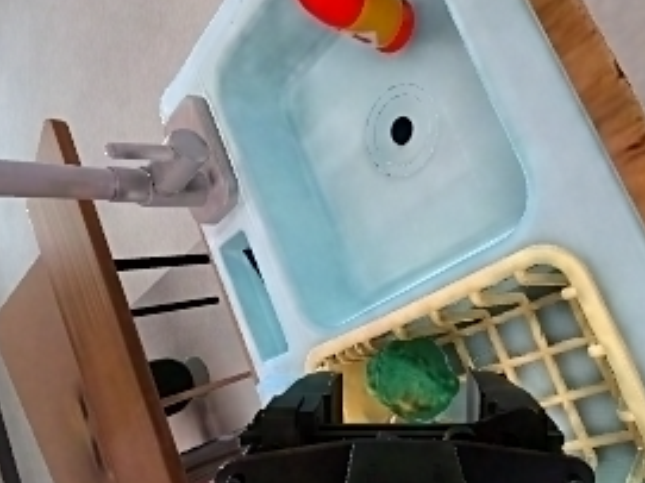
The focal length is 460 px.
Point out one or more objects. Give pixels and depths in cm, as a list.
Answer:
- gray faucet handle [172, 155]: 29.6 cm
- blue sink [341, 177]: 34.6 cm
- green broccoli toy [427, 377]: 23.9 cm
- yellow dish rack [629, 391]: 16.0 cm

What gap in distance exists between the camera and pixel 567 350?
0.763ft

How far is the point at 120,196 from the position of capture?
1.019 ft

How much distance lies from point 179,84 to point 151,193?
108 mm

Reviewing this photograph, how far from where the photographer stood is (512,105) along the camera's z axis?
200 millimetres

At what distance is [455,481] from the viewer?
3.73 inches

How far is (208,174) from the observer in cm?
34.7

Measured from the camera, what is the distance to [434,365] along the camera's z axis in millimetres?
243

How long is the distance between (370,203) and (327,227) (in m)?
0.039

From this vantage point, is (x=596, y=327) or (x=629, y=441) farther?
(x=629, y=441)

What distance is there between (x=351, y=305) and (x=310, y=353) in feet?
0.168

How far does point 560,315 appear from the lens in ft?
0.771

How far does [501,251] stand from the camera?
0.673ft

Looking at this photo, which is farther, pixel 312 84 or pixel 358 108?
pixel 312 84

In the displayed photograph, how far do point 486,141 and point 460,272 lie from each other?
9.0cm

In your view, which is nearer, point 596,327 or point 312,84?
point 596,327

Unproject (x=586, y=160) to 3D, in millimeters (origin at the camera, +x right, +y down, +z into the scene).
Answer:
(108, -33, 178)

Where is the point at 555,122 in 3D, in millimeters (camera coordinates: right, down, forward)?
(99, -49, 187)
